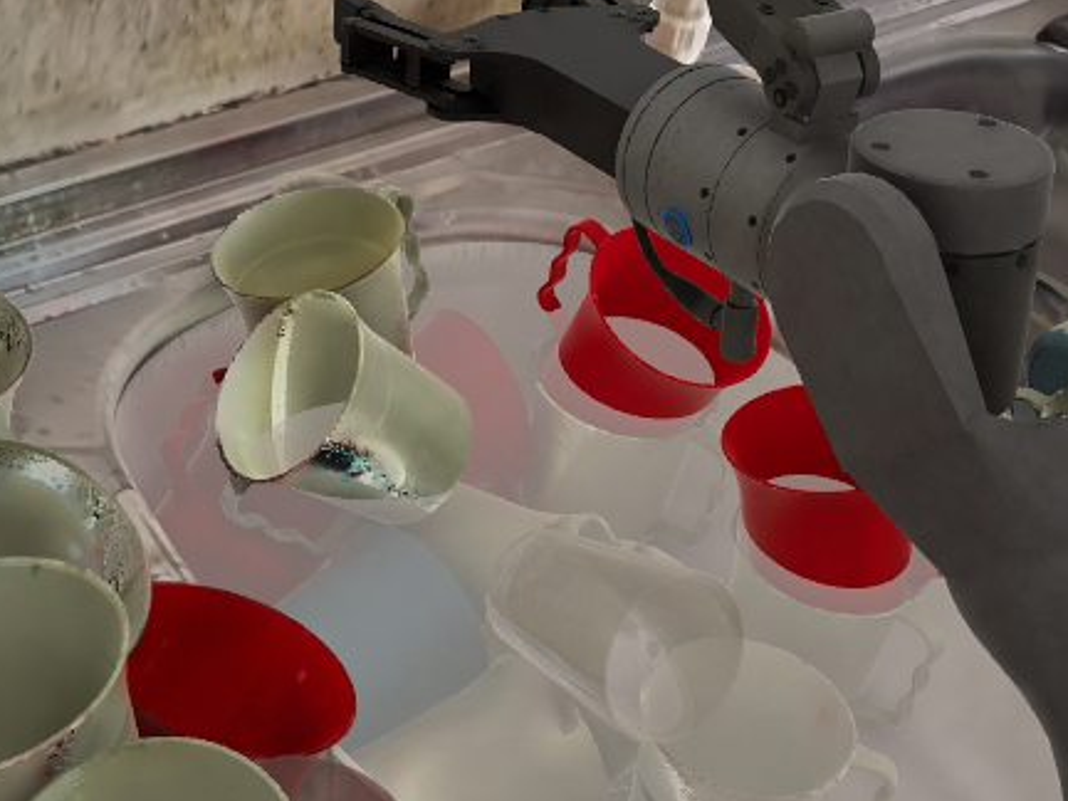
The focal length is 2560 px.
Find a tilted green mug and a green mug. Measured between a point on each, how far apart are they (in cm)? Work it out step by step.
Tilted green mug: pixel (414, 443), depth ≈ 104.8 cm
Green mug: pixel (11, 708), depth ≈ 74.8 cm
Difference across the image ≈ 11.8 cm
Depth difference = 104.8 - 74.8 = 30.0 cm
Total distance = √(difference across the image² + depth difference²) = √(11.8² + 30.0²) = 32.2 cm
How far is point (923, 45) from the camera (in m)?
1.43
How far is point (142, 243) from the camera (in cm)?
112.4
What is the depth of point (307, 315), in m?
1.07
